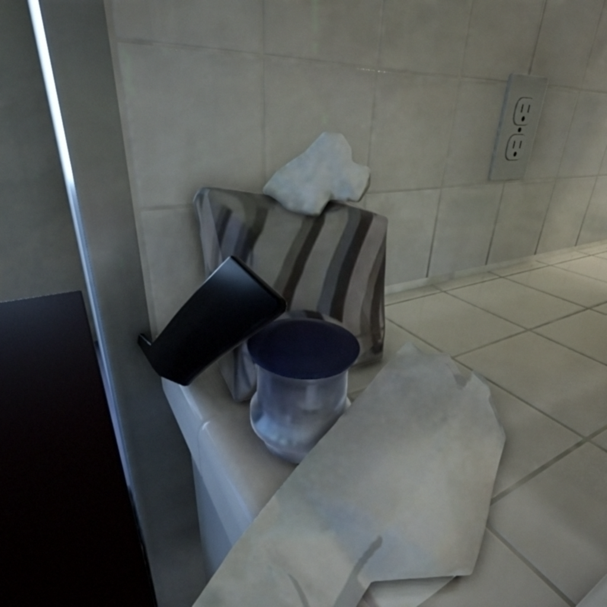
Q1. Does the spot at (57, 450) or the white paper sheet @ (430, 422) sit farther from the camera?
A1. The spot at (57, 450).

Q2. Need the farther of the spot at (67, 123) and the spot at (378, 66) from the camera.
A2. The spot at (378, 66).

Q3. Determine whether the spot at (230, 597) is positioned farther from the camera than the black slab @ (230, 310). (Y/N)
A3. N.

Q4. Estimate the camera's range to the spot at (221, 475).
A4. About 0.234 m.

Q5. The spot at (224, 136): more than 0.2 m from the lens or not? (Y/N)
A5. Y.

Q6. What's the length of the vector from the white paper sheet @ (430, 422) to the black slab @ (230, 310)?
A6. About 0.129 m.

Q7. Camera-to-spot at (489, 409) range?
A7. About 0.257 m.

